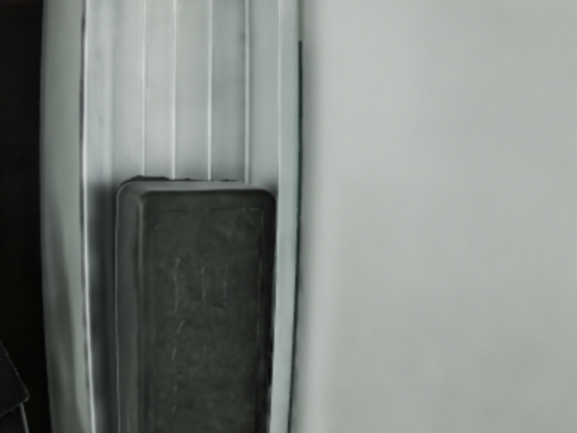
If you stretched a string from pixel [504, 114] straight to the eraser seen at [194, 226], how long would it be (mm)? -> 103
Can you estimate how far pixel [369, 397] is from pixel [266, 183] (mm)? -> 86
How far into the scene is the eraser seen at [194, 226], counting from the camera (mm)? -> 183
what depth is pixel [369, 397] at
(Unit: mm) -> 169
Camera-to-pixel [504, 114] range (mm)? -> 122
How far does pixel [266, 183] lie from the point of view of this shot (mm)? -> 211
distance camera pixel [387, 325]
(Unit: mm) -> 161
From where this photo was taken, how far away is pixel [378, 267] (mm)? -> 165
